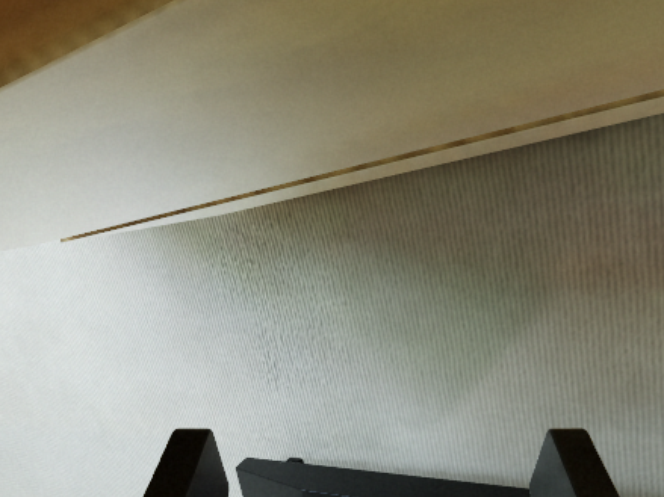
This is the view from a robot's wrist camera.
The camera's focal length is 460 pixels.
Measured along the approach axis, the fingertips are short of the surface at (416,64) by 1 centimetre.
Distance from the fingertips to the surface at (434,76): 7 centimetres.
